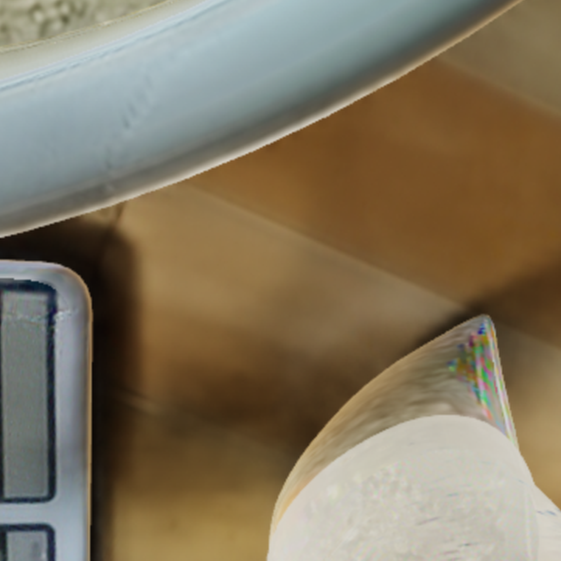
the blue-grey plastic basin near (162,87) camera distance (centimeters): 12
the spot at (336,168) depth (centimeters): 29
distance to the spot at (190,255) minus distance to the spot at (27,201) (centimeters): 17
